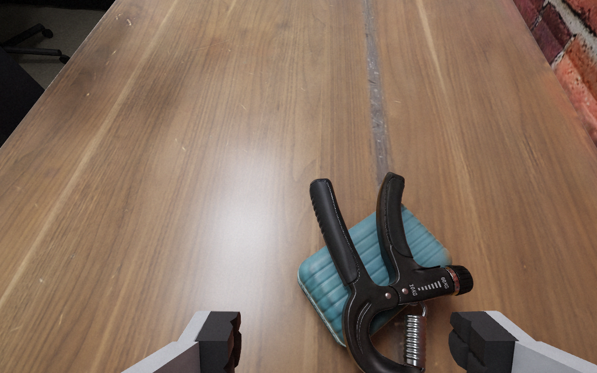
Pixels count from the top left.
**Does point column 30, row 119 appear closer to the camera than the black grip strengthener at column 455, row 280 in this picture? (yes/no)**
No

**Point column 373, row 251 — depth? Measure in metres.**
0.222

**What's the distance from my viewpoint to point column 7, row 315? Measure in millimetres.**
240

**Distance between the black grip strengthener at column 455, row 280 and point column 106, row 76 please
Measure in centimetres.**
49.9

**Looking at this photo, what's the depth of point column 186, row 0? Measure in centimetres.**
49.5

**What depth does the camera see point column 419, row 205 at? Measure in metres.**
0.297

